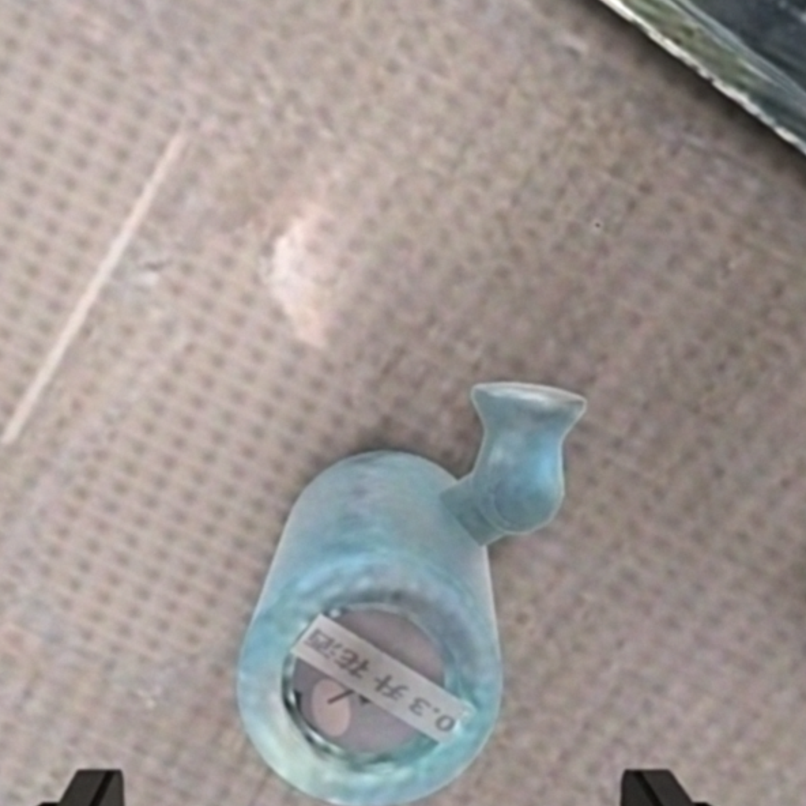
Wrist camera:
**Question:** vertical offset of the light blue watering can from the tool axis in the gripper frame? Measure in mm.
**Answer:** up: 28

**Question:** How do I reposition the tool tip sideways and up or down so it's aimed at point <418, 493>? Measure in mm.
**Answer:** right: 18, up: 32

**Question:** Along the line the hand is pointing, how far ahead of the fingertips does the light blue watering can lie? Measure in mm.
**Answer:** 47

